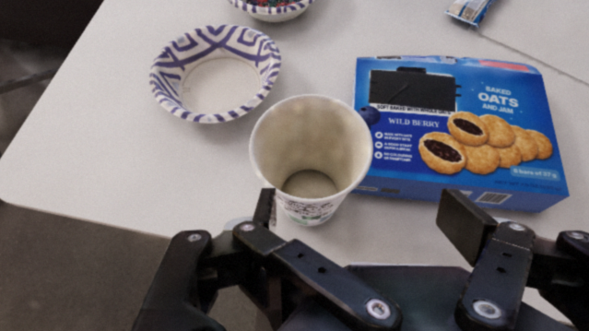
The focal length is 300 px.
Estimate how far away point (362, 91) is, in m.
0.32
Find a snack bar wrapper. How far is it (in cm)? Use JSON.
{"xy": [465, 8], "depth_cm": 40.0}
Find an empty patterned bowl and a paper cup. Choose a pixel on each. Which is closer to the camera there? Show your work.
Empty patterned bowl: pixel (235, 67), depth: about 39.2 cm
Paper cup: pixel (329, 145), depth: about 27.6 cm
Comparison: 27.6 < 39.2
Closer: paper cup
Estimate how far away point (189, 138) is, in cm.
35.4
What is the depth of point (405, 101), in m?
0.31
